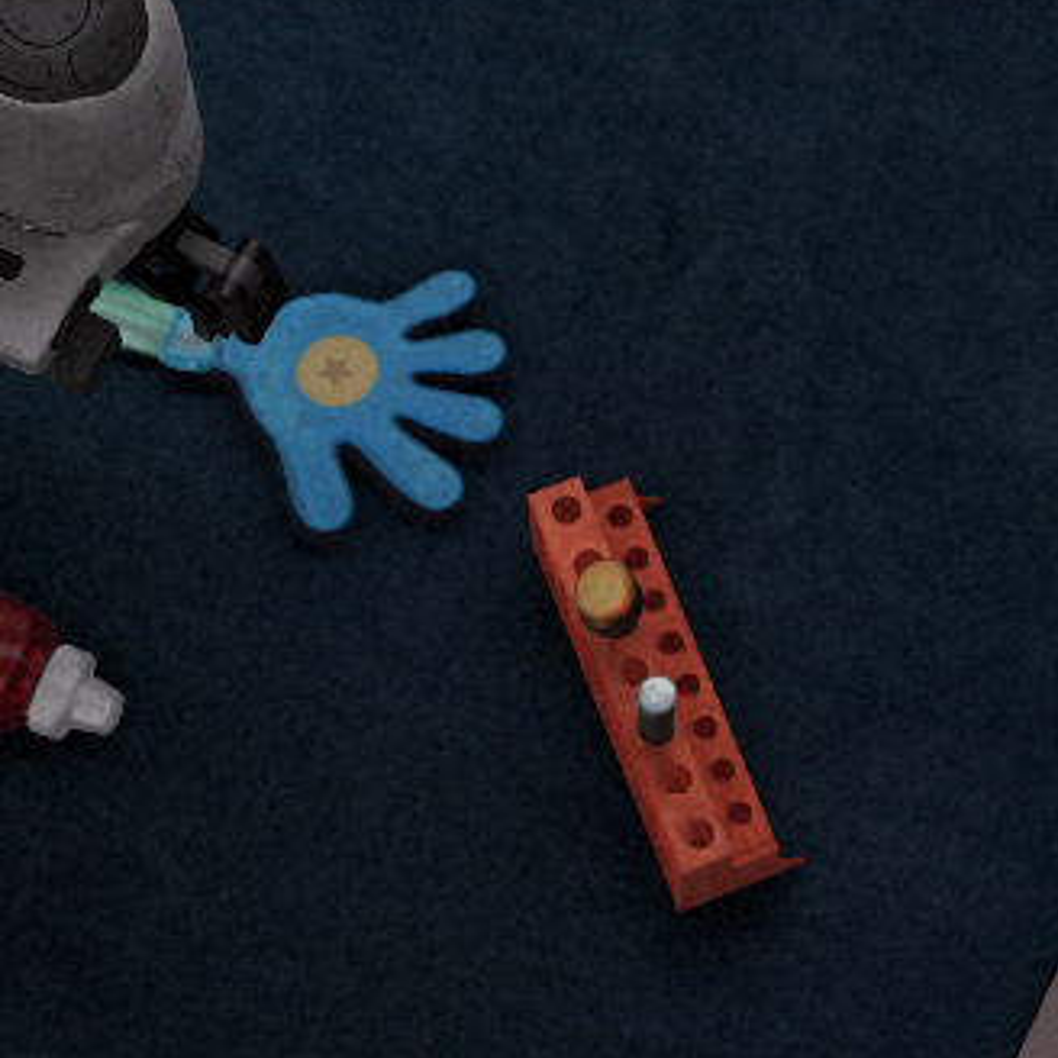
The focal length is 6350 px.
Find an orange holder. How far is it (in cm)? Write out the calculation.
Pixel: (691, 846)
Edges: (577, 478), (741, 886)
Span in pixels = sqrt((741 - 577)^2 + (886 - 478)^2) = 440 px
Physical span: about 19.2 cm
Distance from the camera = focal length * physical span / span in pixels = 6350 * 19.2 / 440 = 277.1 cm
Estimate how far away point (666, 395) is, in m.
2.81
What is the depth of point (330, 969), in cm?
275.3
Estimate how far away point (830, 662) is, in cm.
279.5
